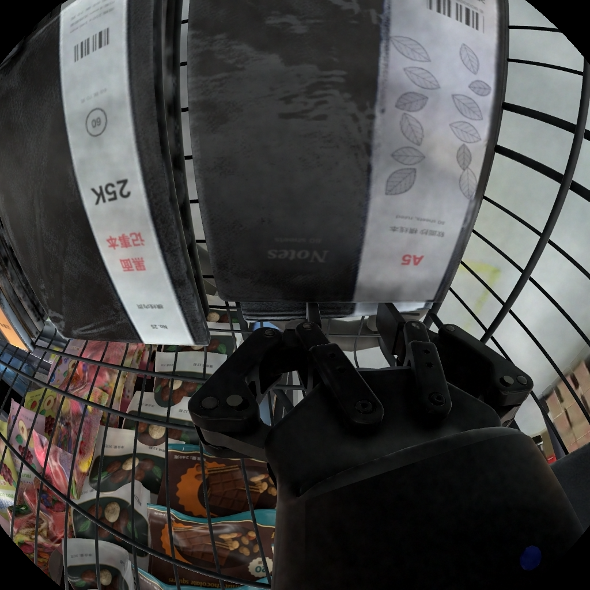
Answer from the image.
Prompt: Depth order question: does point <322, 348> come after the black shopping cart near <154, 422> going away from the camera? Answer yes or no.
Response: no

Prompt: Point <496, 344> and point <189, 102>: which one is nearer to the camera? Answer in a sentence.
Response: Point <189, 102> is closer to the camera.

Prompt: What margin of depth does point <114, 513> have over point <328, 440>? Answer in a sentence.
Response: I'd say 11.9 cm.

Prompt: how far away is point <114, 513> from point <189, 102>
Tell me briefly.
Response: Close to 41.3 cm.

